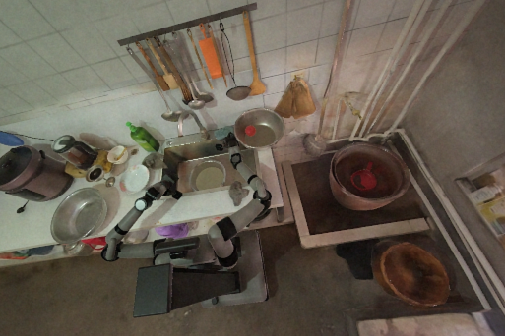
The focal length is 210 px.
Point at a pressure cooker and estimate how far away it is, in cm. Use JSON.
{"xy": [24, 163], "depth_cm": 120.0}
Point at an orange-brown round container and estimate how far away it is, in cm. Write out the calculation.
Position in the image: (397, 263)
Edges: (398, 298), (421, 247)
Size in pixels = √((421 - 398)² + (298 - 247)²) = 56 px
Physical size ≈ 36.0 cm
Distance from the camera = focal length × physical size / size in pixels = 210 × 36.0 / 56 = 135.0 cm
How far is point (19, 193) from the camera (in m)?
1.23
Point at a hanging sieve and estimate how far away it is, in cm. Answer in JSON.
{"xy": [235, 95], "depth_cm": 111.6}
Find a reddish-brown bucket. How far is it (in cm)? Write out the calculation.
Position in the image: (391, 181)
Edges: (370, 142), (370, 210)
Size in pixels = 210 - 142 = 68 px
Physical size ≈ 50.4 cm
Distance from the camera = focal length × physical size / size in pixels = 210 × 50.4 / 68 = 155.6 cm
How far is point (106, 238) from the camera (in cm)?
98.4
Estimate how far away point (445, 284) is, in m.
1.26
